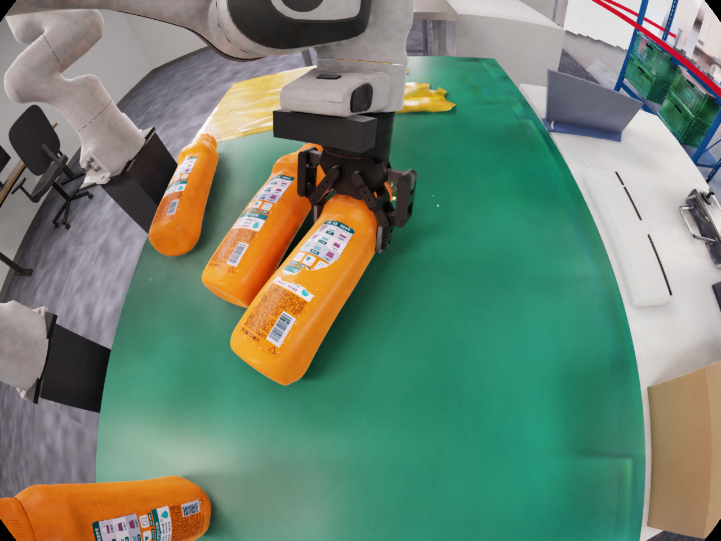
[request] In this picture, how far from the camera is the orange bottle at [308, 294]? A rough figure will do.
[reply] 12 in
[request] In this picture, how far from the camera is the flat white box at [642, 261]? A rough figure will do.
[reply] 13 in
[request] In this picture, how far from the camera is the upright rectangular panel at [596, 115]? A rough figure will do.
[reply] 18 in
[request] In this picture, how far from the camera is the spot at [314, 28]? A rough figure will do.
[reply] 6 in
